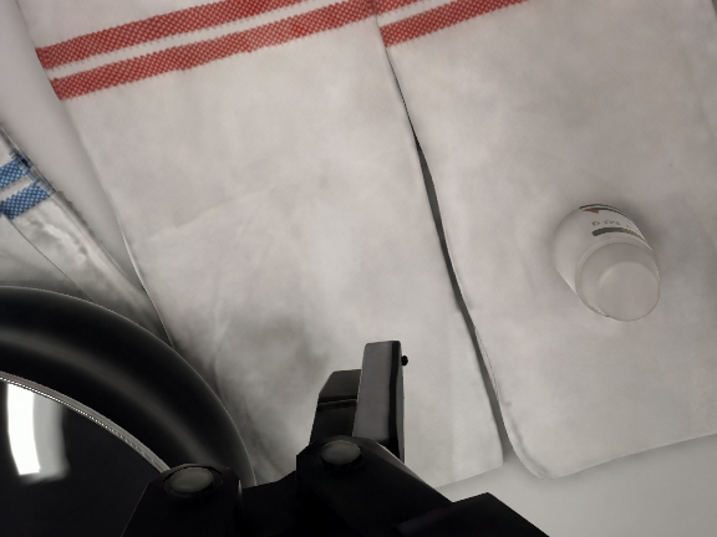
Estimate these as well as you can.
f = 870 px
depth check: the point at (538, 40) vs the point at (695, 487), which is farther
The point at (695, 487).
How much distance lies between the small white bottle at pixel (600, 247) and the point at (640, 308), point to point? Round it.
0.03 meters.
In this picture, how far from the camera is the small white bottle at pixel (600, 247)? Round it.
0.36 meters.
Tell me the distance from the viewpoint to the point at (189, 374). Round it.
0.42 meters.
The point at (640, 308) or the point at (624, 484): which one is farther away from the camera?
The point at (624, 484).
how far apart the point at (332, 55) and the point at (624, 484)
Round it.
0.28 meters.
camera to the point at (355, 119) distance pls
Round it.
0.40 meters.
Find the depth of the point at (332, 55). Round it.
0.39 meters.
